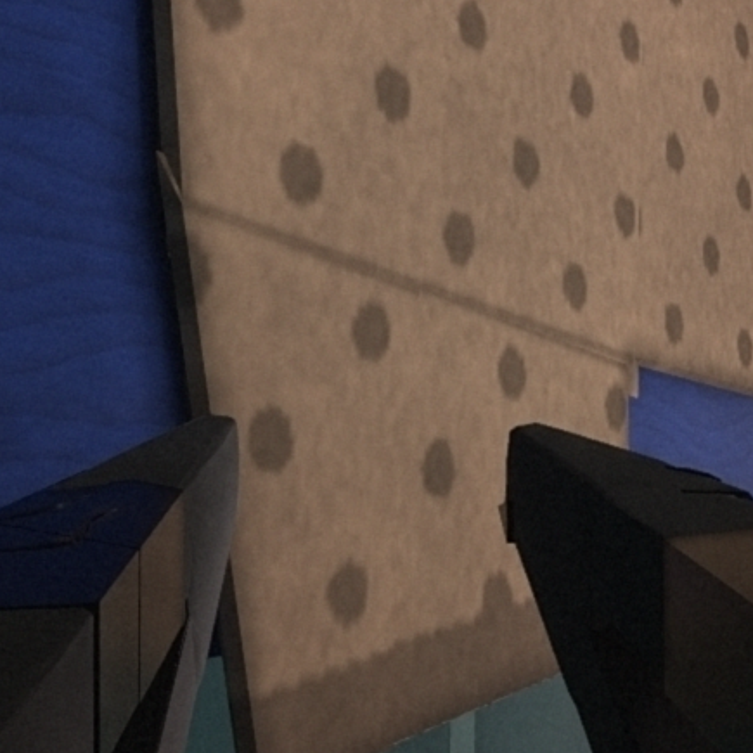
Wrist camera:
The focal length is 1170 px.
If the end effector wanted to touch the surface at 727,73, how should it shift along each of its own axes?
Right: 0.087 m, down: 0.012 m and forward: 0.160 m.

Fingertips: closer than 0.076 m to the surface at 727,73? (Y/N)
N.

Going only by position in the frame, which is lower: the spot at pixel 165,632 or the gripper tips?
The spot at pixel 165,632.

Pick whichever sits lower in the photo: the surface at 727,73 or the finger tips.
The finger tips.

